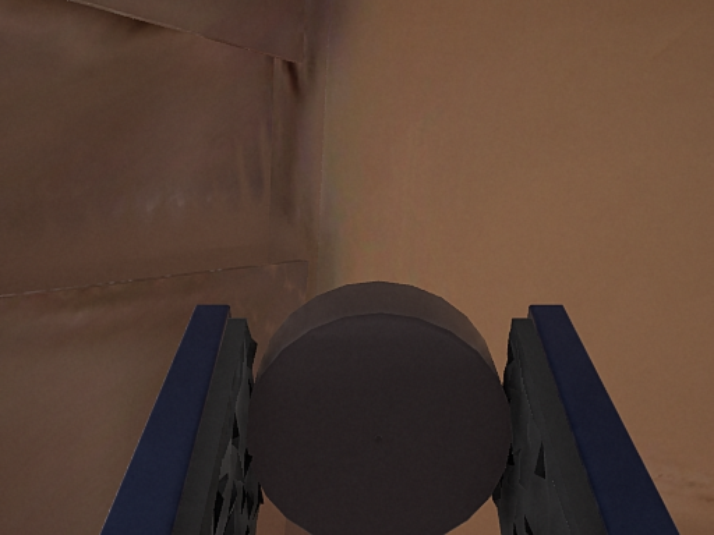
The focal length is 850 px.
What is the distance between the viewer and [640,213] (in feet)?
1.16

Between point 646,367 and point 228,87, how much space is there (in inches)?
8.23

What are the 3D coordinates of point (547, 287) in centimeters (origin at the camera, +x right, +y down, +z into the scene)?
(8.2, 0.9, 36.5)

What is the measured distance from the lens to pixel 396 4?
1.216 feet

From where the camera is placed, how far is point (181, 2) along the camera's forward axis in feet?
0.90

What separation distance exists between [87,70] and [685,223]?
0.788 ft

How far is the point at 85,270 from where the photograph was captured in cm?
25.3

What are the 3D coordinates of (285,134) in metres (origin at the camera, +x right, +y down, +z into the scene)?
(-0.033, -0.061, 0.392)

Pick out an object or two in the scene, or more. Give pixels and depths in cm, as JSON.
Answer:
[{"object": "short black cylinder", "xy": [331, 413], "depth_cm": 8.7}]

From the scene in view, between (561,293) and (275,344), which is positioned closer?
(275,344)

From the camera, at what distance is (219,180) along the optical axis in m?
0.34

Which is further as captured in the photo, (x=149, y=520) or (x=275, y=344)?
(x=275, y=344)

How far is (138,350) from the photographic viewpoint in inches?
10.28

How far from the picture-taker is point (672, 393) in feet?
1.17

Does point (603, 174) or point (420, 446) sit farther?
point (603, 174)

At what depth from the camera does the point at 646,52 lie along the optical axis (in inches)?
13.66

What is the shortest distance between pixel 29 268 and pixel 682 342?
25.8cm

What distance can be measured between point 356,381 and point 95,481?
18.5 cm
